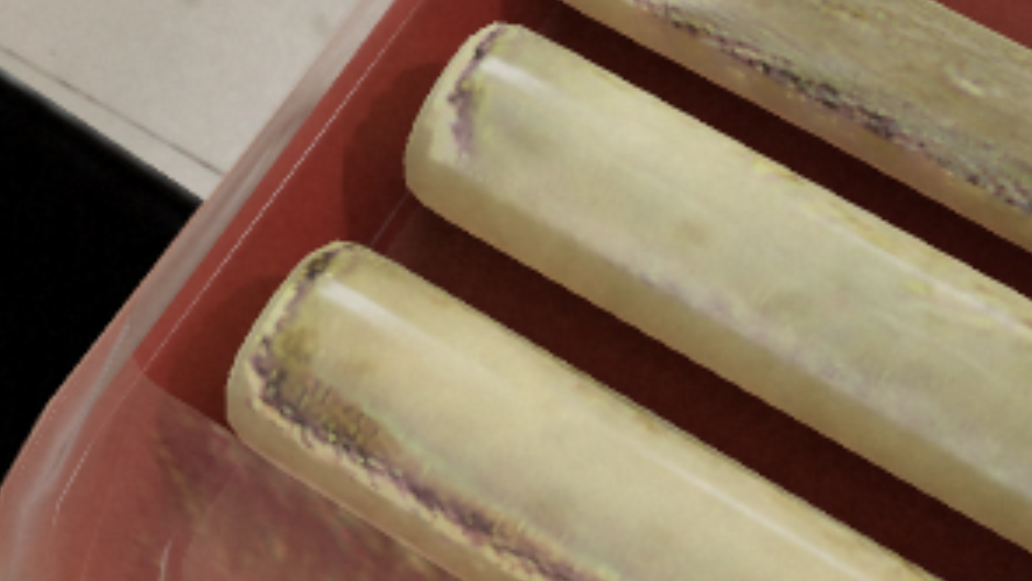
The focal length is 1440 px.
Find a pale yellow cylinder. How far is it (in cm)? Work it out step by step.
Position in the image: (844, 365)
Opposite edges: (764, 398), (868, 214)
Span in the image = √((868 − 764)² + (398 − 214)²) = 211 px
Actual span ≈ 4.7 cm
Distance = focal length × actual span / span in the image = 1440 × 4.7 / 211 = 32.1 cm
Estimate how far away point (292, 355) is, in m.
0.286
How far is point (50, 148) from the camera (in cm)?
70.4
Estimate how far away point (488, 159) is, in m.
0.316
